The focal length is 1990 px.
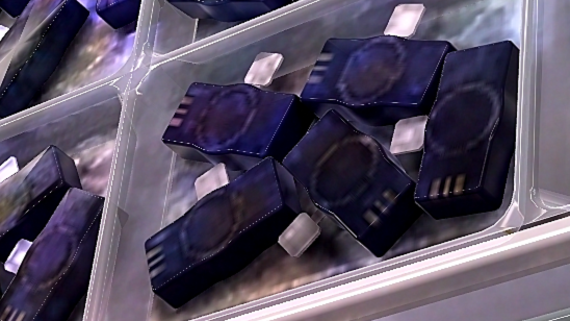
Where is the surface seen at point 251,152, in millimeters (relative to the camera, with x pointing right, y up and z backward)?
(-7, 2, -395)

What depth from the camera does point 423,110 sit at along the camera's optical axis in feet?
1.223

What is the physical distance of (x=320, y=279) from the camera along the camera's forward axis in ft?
1.227

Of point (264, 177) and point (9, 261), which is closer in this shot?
point (264, 177)

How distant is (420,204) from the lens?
35.9 cm

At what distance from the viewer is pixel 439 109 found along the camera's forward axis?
14.47 inches

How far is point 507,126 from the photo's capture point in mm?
358

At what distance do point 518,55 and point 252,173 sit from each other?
2.33 inches

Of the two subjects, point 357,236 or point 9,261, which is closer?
point 357,236

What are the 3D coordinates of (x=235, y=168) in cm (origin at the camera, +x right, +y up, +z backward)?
(-1.0, -0.2, -40.5)

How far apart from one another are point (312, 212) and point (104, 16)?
94mm

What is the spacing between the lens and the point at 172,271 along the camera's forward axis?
39.0 centimetres

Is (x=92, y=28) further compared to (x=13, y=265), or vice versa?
(x=92, y=28)

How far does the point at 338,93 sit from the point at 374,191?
2.9 centimetres

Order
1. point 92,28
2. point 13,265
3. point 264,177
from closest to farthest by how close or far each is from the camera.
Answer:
point 264,177
point 13,265
point 92,28

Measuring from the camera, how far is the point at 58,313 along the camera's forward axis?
1.351 ft

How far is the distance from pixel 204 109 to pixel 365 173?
5.3 cm

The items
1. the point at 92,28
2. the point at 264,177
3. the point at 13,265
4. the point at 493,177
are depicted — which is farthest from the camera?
the point at 92,28

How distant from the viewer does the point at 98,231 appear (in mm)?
415

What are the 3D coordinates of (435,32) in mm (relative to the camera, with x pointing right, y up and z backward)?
(30, 25, -391)

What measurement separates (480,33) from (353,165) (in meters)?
0.037

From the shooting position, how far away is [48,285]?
0.412 m

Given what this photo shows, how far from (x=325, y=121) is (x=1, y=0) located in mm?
129
